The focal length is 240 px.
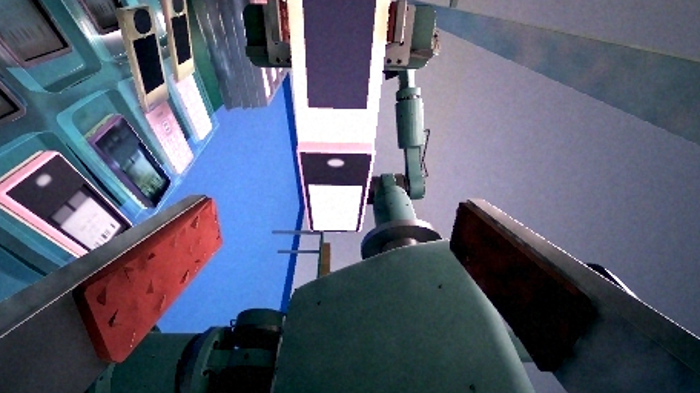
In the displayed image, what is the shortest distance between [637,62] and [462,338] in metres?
0.565

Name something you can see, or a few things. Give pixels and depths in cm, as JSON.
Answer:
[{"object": "closed phone", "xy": [134, 171], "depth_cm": 27.5}, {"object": "flip phone", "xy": [341, 118], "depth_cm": 15.8}, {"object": "open phone", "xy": [146, 68], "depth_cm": 27.4}]

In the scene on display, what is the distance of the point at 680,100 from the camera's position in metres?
0.398

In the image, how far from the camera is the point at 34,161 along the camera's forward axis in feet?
0.596

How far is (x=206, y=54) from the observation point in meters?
0.458

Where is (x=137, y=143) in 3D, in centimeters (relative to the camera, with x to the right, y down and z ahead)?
(-25.6, -6.3, 27.5)

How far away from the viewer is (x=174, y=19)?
1.027 ft

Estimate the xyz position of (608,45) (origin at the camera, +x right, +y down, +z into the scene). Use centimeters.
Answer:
(49.2, -29.0, 50.1)

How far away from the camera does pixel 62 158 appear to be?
196 mm

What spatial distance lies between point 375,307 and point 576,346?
0.333 meters

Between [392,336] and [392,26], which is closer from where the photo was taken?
[392,26]

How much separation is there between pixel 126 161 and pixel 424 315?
1.343 ft

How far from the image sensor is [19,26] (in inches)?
6.84

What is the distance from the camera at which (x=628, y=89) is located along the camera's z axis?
46.5 centimetres

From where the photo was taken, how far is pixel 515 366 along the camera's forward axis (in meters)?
0.264

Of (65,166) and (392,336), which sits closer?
(65,166)

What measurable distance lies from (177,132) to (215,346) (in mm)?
347

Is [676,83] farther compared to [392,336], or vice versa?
[676,83]
